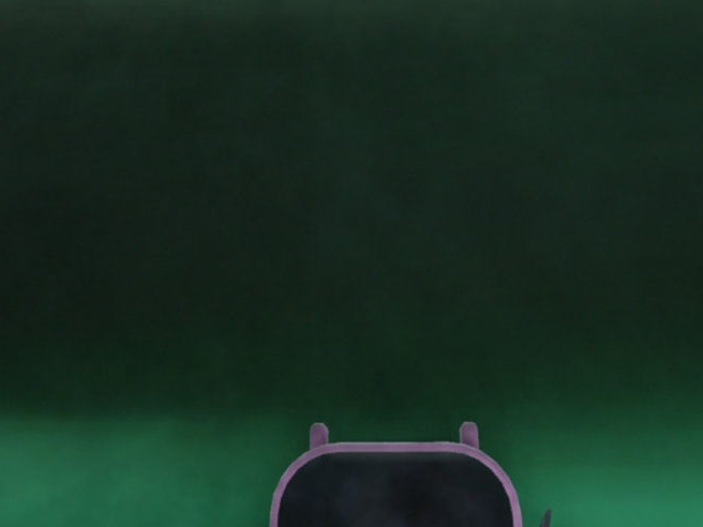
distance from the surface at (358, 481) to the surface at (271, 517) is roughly 0.014 m
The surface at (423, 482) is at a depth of 0.091 m.
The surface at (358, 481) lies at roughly 0.092 m from the camera.
